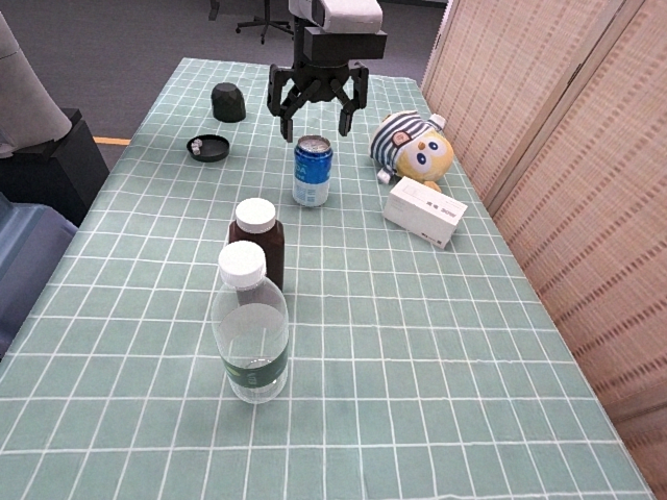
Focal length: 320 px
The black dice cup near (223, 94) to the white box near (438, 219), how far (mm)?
537 millimeters
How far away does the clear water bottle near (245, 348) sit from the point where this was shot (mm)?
250 millimeters
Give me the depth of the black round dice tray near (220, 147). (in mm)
673 millimeters
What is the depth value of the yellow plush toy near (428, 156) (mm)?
607 millimeters
